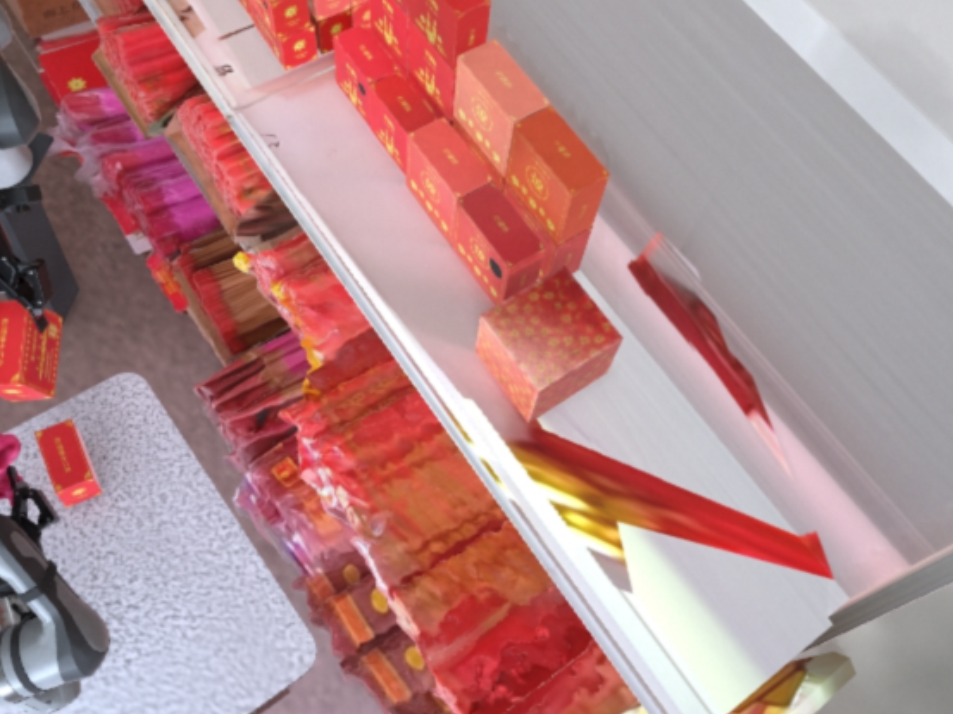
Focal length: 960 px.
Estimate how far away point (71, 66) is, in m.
2.690
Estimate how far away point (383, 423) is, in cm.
169.1
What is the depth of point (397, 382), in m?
1.749
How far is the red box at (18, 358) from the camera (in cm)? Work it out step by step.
Real size ~ 13.2 cm
Endpoints: (13, 401), (25, 310)
Apparent size = sqrt((25 - 13)**2 + (401 - 310)**2) = 92 px
Depth = focal length * real size / apparent size = 960 * 13.2 / 92 = 137.7 cm
